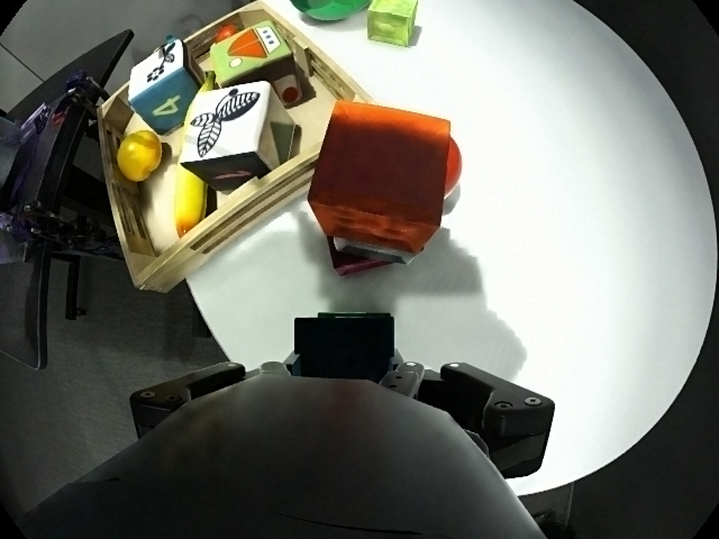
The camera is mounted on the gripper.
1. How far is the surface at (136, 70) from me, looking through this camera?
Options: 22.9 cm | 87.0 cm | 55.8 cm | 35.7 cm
22.9 cm
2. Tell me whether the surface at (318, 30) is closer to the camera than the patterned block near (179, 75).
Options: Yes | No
No
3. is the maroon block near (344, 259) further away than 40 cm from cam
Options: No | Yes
No
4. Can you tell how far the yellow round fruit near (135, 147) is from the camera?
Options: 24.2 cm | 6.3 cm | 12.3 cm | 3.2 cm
24.2 cm
